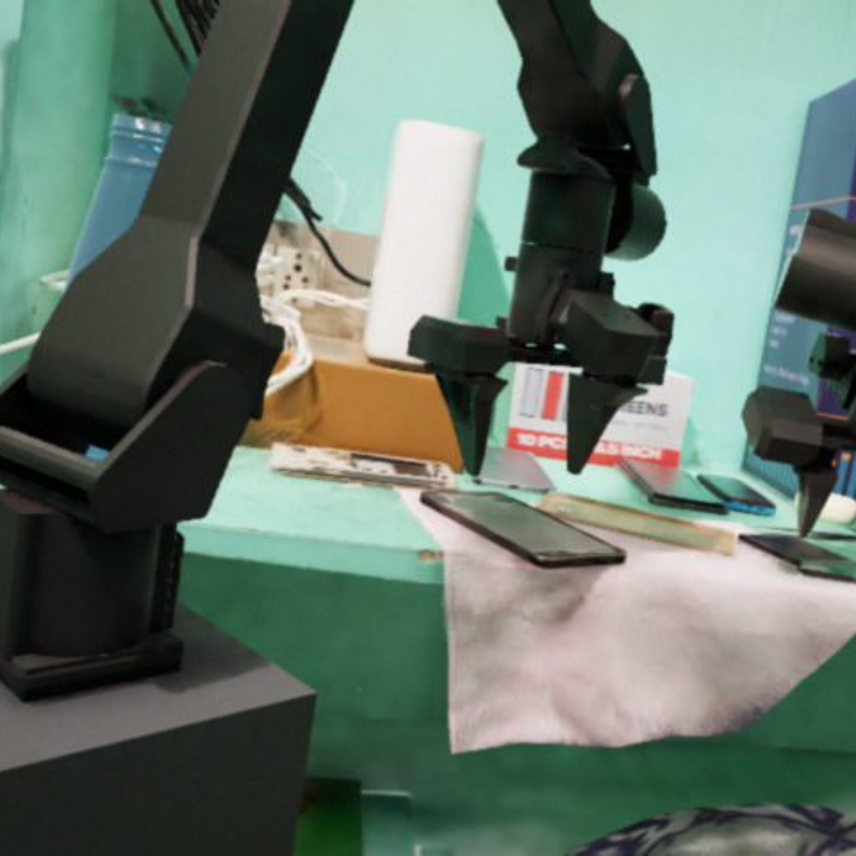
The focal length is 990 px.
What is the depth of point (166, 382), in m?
0.363
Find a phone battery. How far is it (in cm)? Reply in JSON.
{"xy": [815, 557], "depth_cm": 75.2}
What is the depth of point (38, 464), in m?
0.353
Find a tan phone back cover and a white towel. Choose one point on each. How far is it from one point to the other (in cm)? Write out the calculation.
Tan phone back cover: at (666, 534), depth ≈ 76.2 cm
White towel: at (551, 635), depth ≈ 64.3 cm
Gap across the image ≈ 10.5 cm
Depth gap = 76.2 - 64.3 = 11.9 cm
Distance = sqrt(gap across the image^2 + depth gap^2) = sqrt(10.5^2 + 11.9^2) = 15.9 cm
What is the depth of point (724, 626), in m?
0.666
